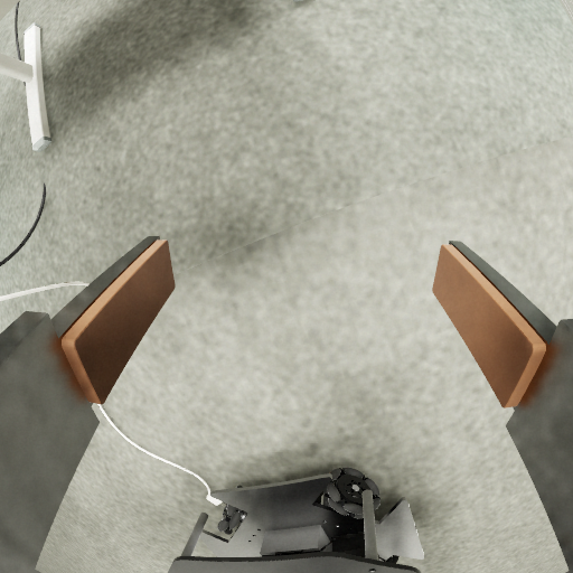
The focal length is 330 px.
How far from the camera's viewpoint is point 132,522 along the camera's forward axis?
2.890 feet

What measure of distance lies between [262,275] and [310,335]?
0.148 m

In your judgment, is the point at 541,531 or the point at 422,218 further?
the point at 541,531

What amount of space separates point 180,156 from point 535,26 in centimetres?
85.8

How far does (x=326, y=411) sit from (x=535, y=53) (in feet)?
3.050

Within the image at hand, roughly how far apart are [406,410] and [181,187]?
25.92 inches

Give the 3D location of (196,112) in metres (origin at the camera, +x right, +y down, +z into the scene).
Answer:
(-0.185, -0.348, 0.586)

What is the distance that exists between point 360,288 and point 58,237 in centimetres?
73.0

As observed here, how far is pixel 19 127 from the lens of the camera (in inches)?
25.84

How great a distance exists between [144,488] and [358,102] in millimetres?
1150

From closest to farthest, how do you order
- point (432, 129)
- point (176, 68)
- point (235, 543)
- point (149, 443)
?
point (432, 129) → point (176, 68) → point (235, 543) → point (149, 443)

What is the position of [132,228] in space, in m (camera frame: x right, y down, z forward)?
(-0.333, -0.122, 0.654)

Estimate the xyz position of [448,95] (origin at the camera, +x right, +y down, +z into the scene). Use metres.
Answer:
(0.306, -0.368, 0.507)

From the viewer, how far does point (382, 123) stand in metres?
0.541

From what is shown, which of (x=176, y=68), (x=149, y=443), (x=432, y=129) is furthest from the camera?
(x=149, y=443)

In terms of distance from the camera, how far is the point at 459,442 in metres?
0.641

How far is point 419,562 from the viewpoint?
2.446 feet

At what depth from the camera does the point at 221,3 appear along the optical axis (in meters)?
0.528

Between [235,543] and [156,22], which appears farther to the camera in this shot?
[235,543]

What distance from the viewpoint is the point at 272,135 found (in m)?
0.575

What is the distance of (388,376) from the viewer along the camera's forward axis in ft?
2.079

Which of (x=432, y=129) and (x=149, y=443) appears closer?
(x=432, y=129)

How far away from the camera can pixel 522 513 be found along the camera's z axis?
66.1 centimetres
